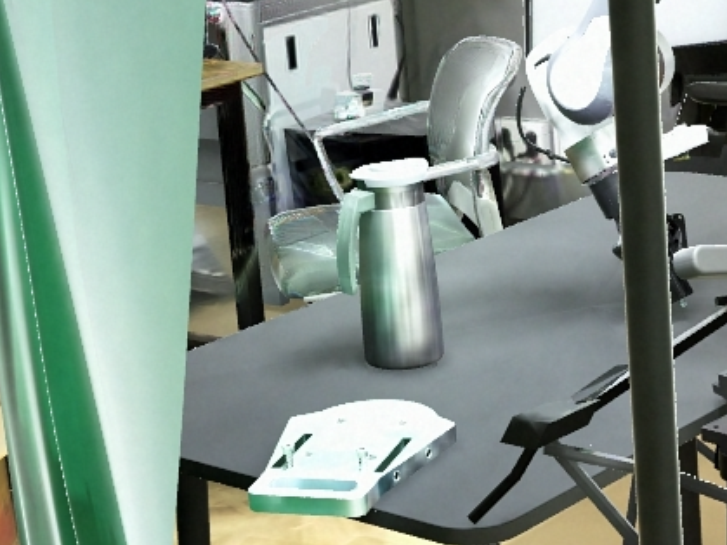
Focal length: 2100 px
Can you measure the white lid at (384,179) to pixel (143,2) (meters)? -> 0.83 meters
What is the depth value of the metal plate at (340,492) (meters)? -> 2.06 meters
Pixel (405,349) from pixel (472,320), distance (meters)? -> 0.20 meters
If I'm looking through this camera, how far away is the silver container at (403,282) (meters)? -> 2.44 meters
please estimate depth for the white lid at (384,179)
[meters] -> 2.41 meters
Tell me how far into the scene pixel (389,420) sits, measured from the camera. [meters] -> 2.25 meters
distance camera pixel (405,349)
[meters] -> 2.46 meters
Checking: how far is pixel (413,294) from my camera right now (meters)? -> 2.45 meters
